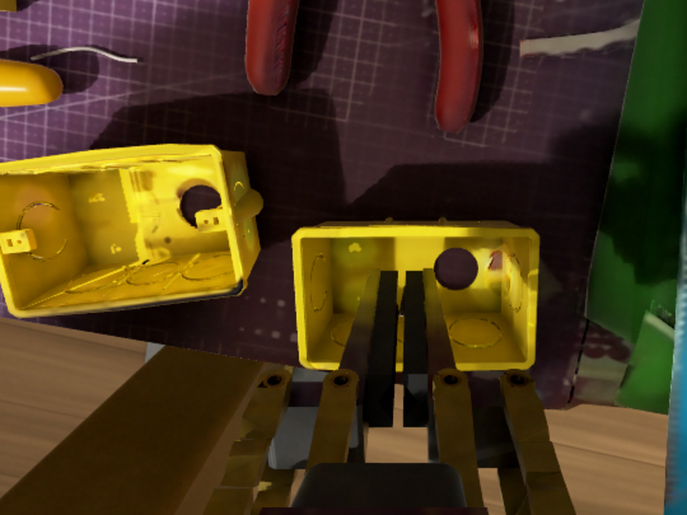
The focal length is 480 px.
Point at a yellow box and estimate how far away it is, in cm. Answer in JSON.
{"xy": [122, 202], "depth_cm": 24.5}
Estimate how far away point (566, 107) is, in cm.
23.8
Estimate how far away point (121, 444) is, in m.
0.552
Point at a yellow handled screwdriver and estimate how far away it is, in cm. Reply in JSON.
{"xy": [18, 79], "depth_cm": 21.5}
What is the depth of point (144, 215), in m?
0.246
